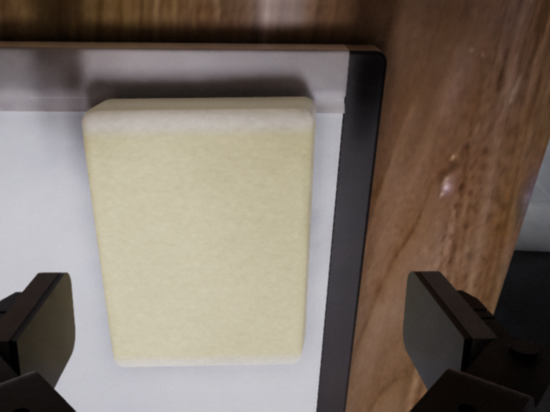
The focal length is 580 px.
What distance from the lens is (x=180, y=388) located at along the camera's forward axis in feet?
0.815

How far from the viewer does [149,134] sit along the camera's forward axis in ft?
0.590

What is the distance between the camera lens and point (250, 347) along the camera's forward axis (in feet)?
0.717

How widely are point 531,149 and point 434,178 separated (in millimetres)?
37

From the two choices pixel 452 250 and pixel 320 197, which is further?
pixel 452 250

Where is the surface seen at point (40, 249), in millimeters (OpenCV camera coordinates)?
(-88, 17, 215)

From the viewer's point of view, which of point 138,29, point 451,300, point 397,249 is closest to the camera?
point 451,300

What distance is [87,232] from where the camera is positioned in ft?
0.698

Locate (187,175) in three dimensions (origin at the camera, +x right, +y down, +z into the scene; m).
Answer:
(-0.028, -0.010, 0.186)

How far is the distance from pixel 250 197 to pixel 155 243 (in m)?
0.036

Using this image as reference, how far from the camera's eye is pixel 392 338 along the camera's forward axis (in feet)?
0.850

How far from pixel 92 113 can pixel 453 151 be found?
131mm

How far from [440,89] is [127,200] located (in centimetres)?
11.6

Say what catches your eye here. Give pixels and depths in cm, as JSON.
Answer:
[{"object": "pale yellow sponge", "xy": [164, 209], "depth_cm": 19.1}]

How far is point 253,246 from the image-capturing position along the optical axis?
19.9 cm

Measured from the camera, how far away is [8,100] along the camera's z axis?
18.9cm

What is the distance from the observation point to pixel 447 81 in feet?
0.687

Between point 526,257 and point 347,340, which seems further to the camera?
point 526,257
